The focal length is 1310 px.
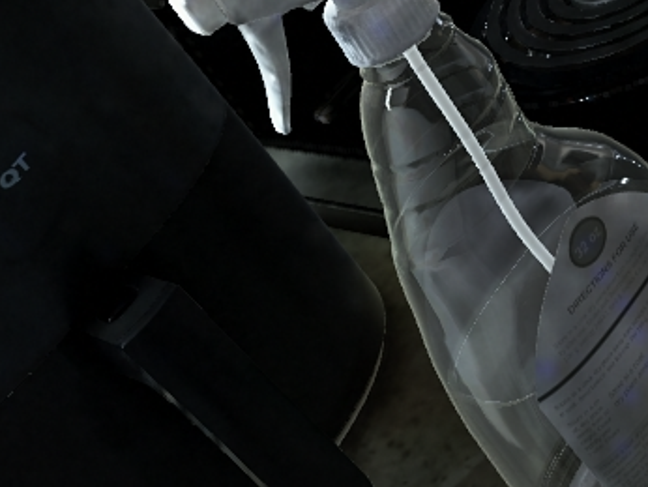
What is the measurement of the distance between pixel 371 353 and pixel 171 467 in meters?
0.123

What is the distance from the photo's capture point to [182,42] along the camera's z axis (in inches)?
28.69

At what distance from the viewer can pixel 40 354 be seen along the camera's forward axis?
0.515 metres

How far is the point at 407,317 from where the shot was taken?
67.7 centimetres

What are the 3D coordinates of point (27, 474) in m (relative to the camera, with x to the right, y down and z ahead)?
(-0.120, 0.093, 0.522)

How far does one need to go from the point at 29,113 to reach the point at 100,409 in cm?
12.4

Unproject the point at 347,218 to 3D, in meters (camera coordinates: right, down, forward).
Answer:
(0.014, -0.015, 0.770)

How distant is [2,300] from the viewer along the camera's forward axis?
503 millimetres

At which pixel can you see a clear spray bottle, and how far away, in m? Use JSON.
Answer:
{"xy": [536, 278], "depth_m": 0.420}

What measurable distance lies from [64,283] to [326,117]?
10.81 inches

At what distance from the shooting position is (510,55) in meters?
0.678

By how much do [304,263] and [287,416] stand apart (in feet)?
0.339

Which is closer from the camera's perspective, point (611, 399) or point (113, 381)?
point (611, 399)

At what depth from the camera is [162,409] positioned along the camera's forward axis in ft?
1.803

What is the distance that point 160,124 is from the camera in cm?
54.5

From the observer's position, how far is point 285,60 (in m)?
0.389
